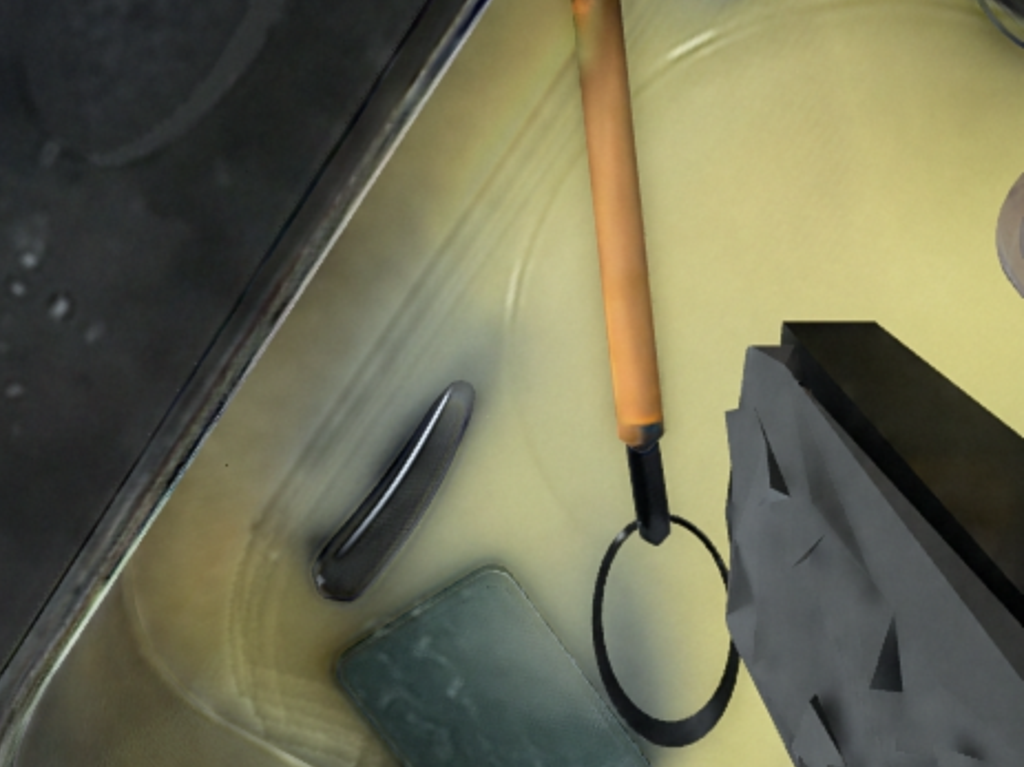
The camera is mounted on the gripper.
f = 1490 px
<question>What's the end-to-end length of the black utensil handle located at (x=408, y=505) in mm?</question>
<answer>86 mm</answer>
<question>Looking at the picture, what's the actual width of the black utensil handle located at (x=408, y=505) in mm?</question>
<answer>19 mm</answer>
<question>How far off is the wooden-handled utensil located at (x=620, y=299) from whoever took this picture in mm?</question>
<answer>470 mm</answer>
